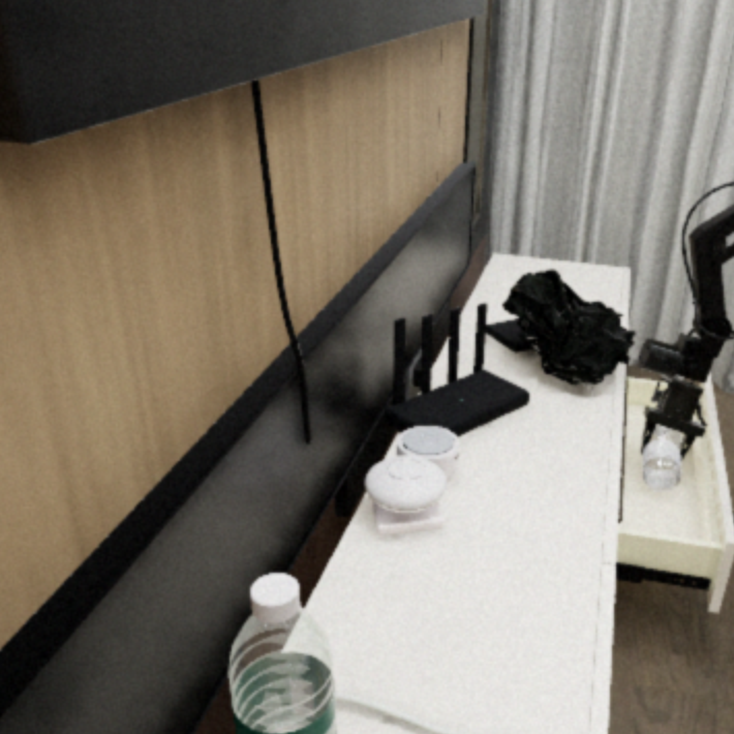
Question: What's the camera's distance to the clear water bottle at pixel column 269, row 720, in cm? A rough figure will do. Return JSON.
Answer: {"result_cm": 50}

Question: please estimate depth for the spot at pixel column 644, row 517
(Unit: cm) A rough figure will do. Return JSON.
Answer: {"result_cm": 132}

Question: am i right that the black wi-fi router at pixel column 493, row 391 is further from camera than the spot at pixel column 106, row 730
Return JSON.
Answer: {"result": true}

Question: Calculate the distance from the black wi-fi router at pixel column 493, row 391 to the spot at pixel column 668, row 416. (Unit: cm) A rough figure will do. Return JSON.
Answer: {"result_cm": 41}

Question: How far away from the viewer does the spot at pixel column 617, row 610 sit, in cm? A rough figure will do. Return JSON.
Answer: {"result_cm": 137}

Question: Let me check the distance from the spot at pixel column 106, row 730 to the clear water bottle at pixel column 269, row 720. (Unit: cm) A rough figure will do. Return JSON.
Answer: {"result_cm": 13}

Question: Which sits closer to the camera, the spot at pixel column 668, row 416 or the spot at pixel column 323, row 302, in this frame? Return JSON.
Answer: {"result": "spot at pixel column 323, row 302"}

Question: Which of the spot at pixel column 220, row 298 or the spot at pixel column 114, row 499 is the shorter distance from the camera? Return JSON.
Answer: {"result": "spot at pixel column 114, row 499"}

